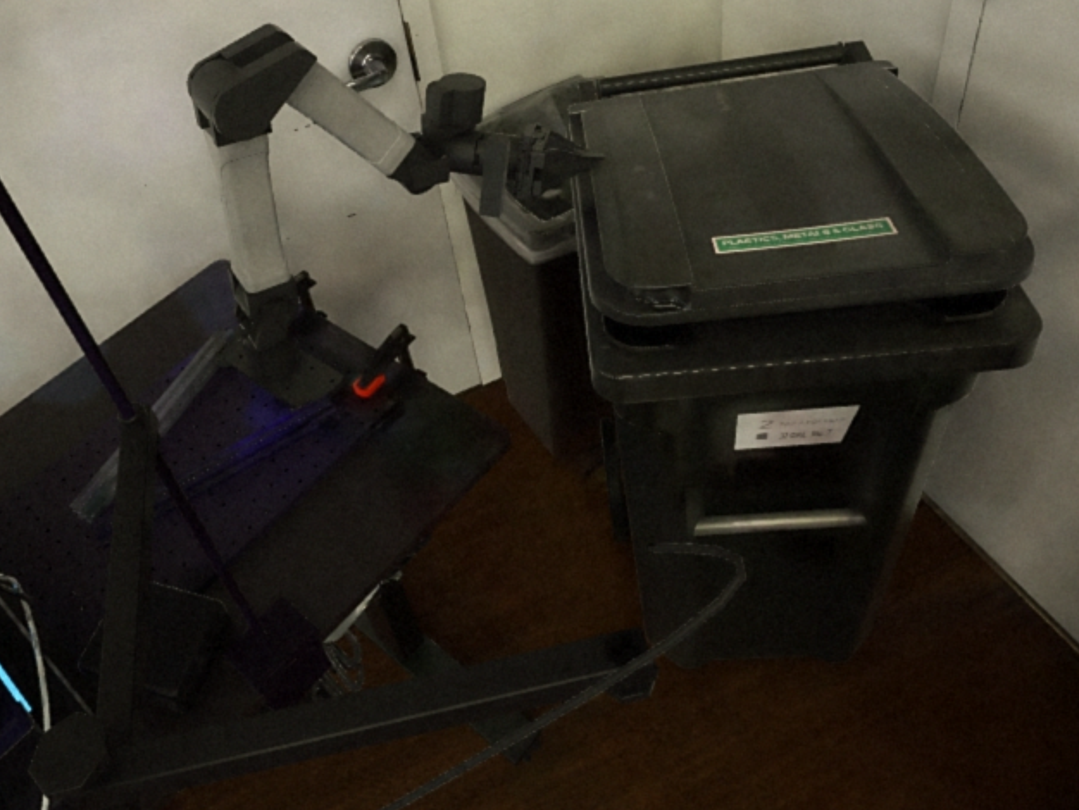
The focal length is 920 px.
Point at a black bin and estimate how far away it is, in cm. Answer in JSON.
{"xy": [774, 281], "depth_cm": 93.2}
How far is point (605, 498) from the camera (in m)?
1.900
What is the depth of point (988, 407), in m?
1.511
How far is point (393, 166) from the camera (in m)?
1.084
